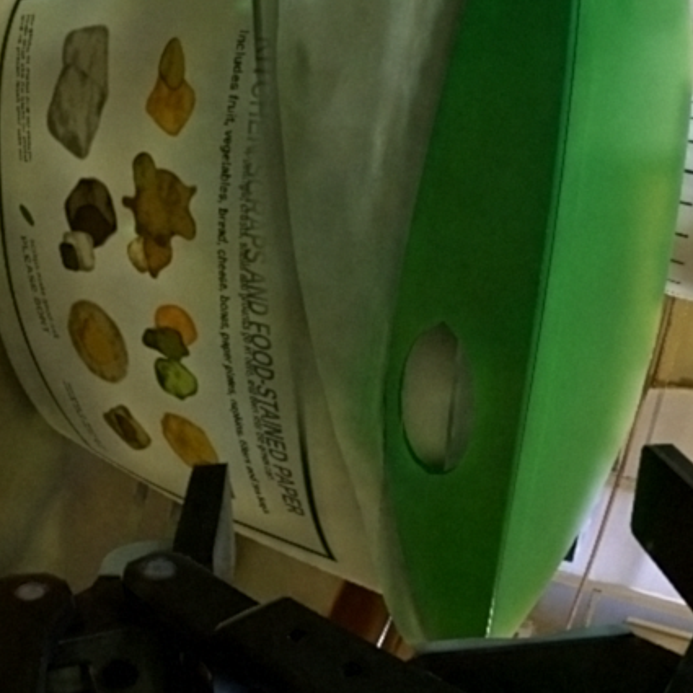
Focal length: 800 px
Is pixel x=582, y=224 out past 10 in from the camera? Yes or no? no
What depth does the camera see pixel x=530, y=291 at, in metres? 0.167 m
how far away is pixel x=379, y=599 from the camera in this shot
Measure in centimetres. 39.3 cm
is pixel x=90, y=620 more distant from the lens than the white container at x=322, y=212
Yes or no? no
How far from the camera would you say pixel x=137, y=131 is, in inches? 8.7 in
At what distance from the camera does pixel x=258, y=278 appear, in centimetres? 21.6 cm
